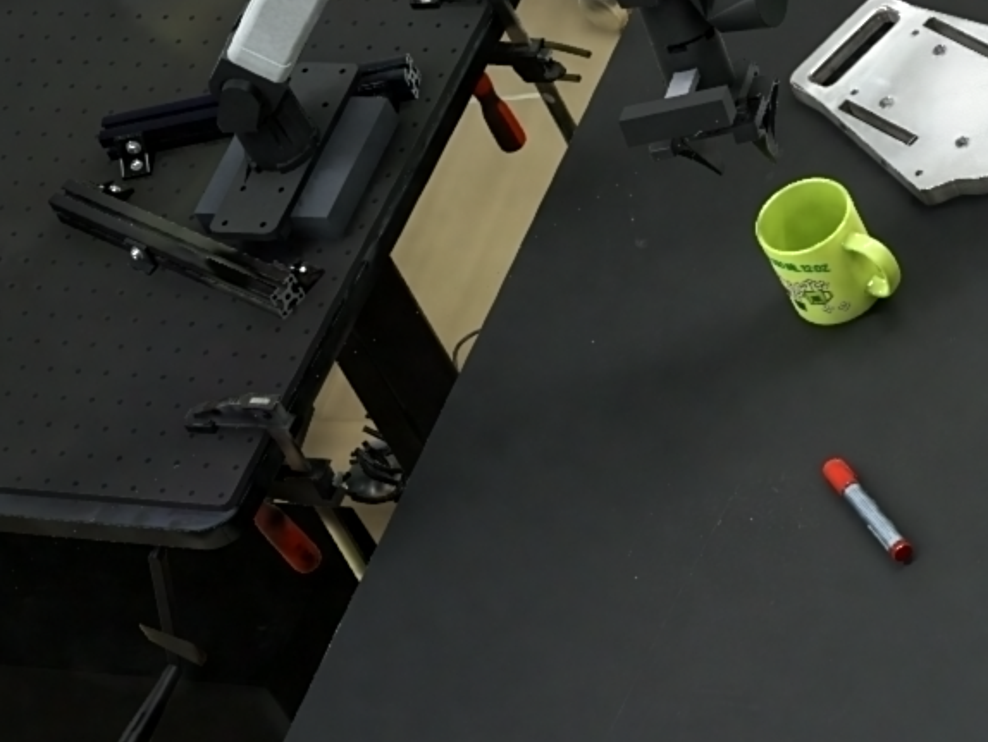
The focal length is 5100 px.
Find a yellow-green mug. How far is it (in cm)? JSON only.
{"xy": [815, 221], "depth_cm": 438.0}
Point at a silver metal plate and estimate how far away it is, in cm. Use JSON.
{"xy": [944, 116], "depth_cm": 445.4}
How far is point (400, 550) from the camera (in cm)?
435.2
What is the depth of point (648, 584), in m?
4.22
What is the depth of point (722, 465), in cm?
428.8
